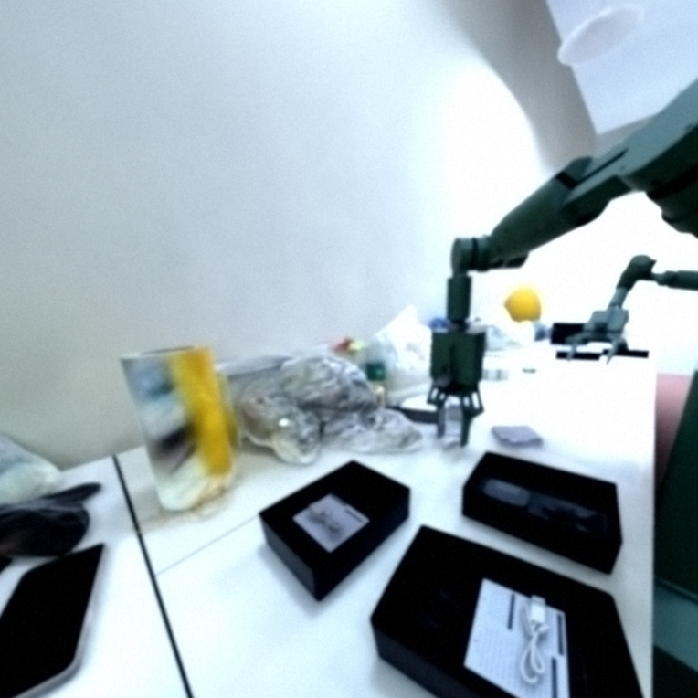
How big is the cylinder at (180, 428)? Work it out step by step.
Physical size ≈ 26.2 cm
Edge pixels: (163, 348), (198, 505)
Size in the image = √((198 - 163)² + (505 - 348)²) = 161 px
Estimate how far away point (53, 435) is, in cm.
55.8
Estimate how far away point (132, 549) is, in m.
0.371
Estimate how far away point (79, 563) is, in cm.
34.0
